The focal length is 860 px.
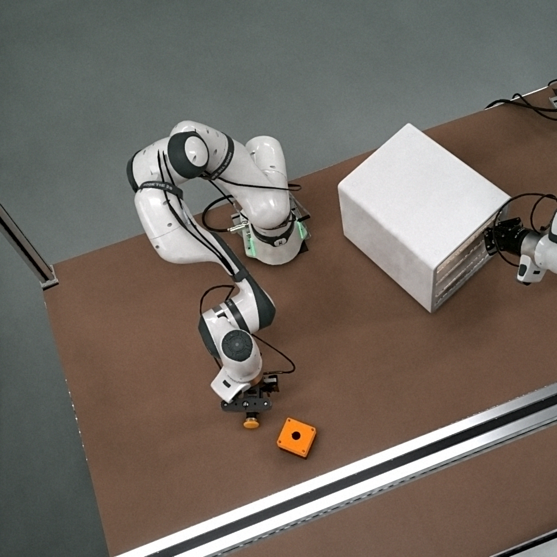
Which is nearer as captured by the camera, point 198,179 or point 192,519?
point 192,519

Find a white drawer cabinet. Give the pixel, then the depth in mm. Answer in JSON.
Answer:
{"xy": [419, 234], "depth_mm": 2163}

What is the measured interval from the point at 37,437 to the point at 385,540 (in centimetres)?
151.3

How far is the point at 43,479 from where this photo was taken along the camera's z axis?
3.054 meters

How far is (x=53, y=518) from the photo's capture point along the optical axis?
2.989m

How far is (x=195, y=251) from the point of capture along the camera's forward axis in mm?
1915

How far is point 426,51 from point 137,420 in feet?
7.179

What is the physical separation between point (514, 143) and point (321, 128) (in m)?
1.155

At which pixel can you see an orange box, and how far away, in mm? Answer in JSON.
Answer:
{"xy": [305, 437], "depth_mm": 2197}

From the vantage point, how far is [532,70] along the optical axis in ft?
11.844

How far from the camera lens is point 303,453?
2180 mm

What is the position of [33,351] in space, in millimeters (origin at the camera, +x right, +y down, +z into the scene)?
(-928, 278, 3279)

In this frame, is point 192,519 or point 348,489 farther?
point 192,519

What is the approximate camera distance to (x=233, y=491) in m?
2.220

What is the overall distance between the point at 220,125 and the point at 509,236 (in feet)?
5.930

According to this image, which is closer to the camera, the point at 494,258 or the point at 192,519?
the point at 192,519

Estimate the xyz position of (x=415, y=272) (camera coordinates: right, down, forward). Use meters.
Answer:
(0.354, -0.016, 2.239)

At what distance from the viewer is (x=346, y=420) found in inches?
89.43

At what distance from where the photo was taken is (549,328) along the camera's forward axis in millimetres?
2317
